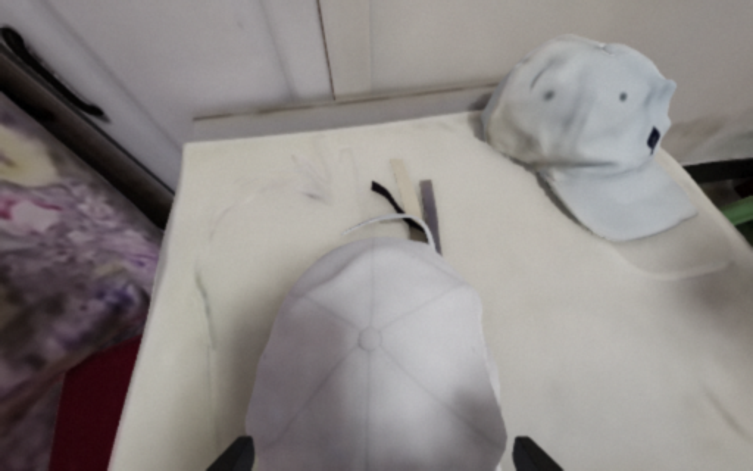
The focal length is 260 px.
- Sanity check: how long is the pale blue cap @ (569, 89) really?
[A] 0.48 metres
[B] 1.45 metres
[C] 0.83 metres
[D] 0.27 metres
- D
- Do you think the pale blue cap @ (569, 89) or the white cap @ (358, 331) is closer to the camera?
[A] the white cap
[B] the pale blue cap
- A
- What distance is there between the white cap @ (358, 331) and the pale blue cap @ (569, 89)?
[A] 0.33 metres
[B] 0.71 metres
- A
